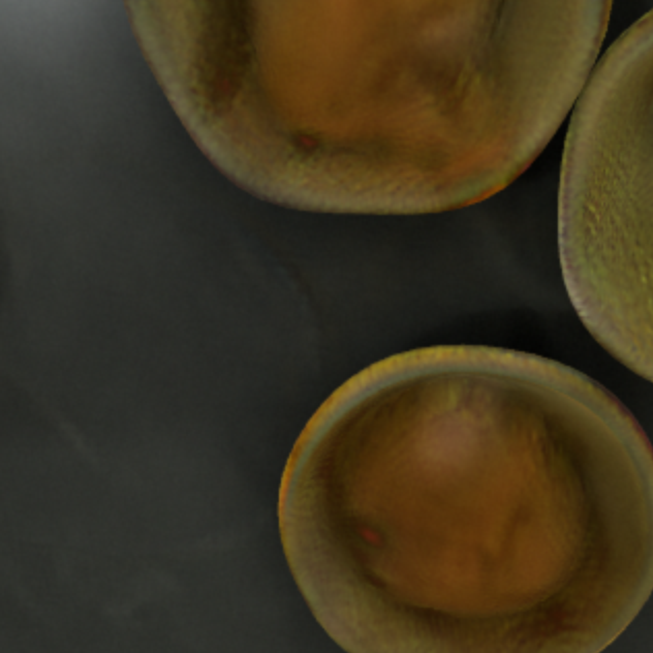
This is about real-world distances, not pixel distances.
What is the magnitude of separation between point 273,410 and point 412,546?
31 mm

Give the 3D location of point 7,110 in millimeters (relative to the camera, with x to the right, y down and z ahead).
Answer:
(-42, -29, 151)

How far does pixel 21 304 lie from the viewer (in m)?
0.161

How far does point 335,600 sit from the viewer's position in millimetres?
150

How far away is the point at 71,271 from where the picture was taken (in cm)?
15.9

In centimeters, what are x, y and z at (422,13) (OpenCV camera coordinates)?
(1.1, -3.5, 12.2)

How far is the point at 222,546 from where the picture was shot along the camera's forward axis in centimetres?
17.3

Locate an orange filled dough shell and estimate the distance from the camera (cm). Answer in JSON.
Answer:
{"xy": [461, 542], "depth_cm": 14.6}

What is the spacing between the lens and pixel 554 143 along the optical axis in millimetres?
145

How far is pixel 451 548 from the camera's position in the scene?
14.7cm

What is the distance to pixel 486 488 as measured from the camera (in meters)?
0.145

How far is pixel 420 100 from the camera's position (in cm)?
12.7
